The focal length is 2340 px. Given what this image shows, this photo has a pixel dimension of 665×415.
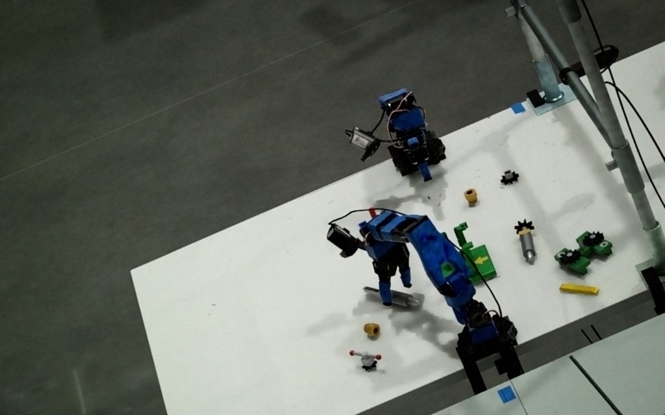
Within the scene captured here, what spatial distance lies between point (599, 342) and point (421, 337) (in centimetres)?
36.7

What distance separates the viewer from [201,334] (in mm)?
4646

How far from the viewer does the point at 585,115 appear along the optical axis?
4.80 meters

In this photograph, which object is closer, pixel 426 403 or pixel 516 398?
pixel 516 398

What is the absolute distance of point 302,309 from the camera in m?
4.59

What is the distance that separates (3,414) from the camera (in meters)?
5.98

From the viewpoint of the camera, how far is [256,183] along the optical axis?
6.44 m

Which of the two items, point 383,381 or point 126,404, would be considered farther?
point 126,404

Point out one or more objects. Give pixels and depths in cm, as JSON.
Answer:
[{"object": "bar", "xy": [588, 291], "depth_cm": 431.7}]

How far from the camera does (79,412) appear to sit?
5.87 m

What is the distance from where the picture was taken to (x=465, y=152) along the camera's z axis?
15.874ft

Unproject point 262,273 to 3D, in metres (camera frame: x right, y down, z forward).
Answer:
(-0.143, 0.135, 4.742)

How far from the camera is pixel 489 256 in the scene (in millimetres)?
4500

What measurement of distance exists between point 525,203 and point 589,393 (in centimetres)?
62.3

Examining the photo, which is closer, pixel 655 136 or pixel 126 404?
pixel 655 136

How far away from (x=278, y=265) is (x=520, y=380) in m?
0.74

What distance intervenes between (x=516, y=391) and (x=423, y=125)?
2.462 ft

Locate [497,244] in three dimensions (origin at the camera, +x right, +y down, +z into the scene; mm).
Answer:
(322, 71, 4545)
